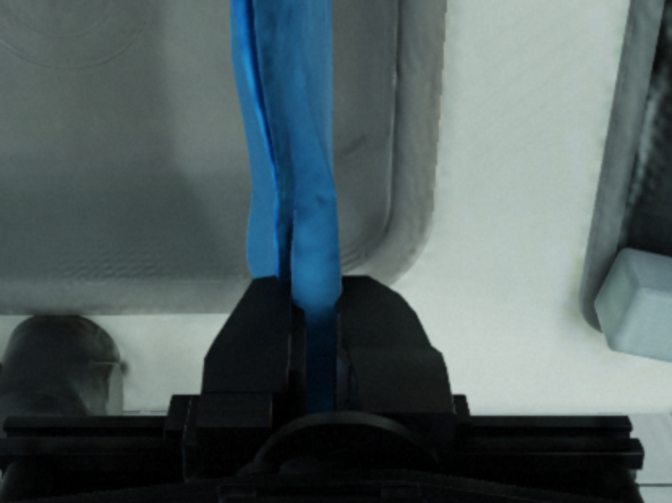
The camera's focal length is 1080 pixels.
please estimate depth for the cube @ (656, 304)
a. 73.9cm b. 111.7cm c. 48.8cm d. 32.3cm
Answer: d
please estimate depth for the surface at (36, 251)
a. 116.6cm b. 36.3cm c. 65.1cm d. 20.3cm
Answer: b
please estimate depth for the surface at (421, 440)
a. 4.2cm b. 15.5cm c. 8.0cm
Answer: b
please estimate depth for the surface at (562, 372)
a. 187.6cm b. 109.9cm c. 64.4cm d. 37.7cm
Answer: d
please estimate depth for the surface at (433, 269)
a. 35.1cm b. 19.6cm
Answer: a
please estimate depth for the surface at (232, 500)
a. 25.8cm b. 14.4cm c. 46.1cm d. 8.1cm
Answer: b
